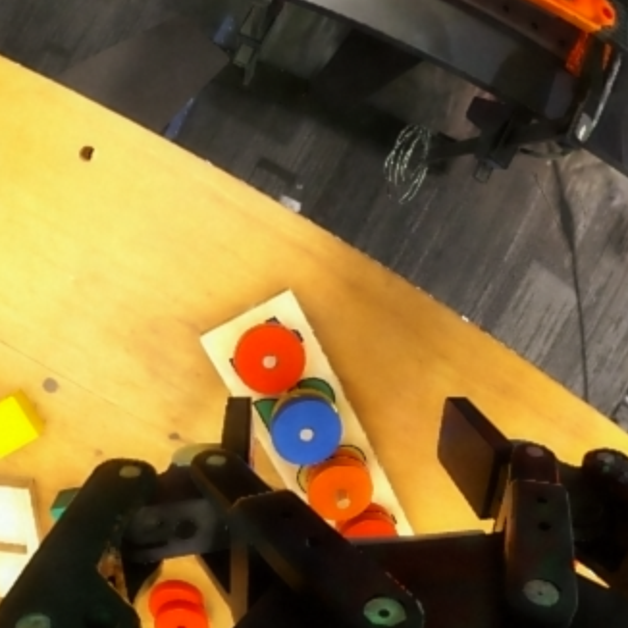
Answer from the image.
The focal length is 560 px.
The real-world distance between the red disc at pixel (253, 343) and the yellow block at pixel (18, 418) is approximately 13.9 cm.
The blue disc at pixel (330, 426) measures 3.8 cm across.
A gripper closing on the red disc at pixel (253, 343) needs an opening of about 3.7 cm.
In this image, the depth of the red disc at pixel (253, 343) is roughly 27.9 cm.
